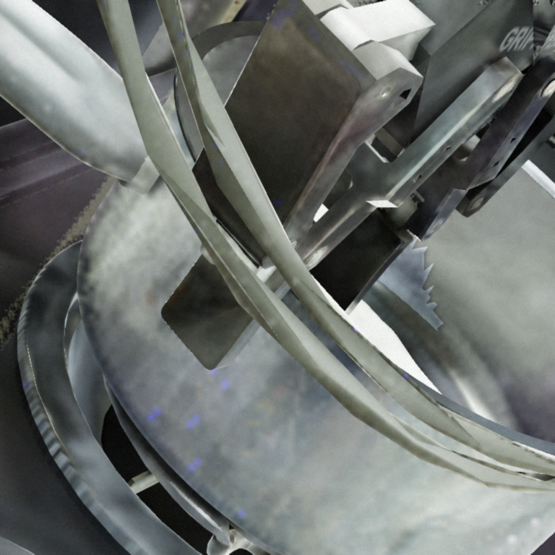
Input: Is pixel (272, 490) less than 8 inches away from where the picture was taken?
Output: No
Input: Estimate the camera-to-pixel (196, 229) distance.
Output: 8.8 inches
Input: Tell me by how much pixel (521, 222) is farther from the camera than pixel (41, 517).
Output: 5.3 inches
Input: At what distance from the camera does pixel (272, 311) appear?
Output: 9.2 inches
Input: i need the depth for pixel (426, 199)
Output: 14.1 inches
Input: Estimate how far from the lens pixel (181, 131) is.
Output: 15.5 inches
